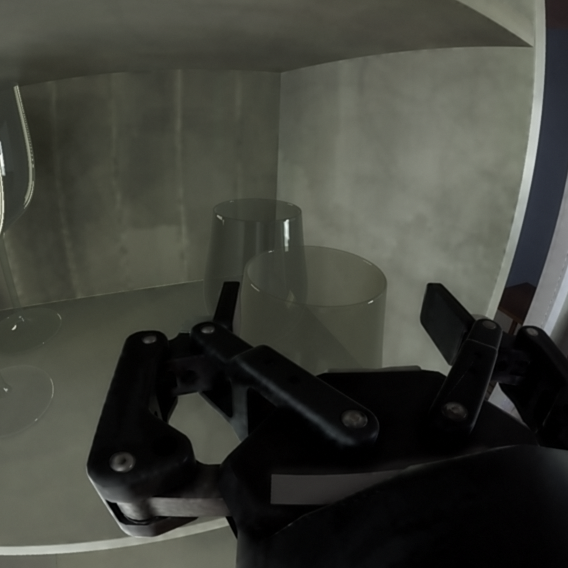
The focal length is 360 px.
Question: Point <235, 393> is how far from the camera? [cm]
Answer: 10 centimetres.

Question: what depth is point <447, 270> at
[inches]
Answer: 7 inches.

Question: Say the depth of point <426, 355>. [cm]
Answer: 21 centimetres.

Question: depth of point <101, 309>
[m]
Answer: 0.33 metres.

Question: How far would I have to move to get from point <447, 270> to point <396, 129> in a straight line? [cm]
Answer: 10 centimetres.

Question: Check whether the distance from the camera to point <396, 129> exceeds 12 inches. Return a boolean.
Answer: False

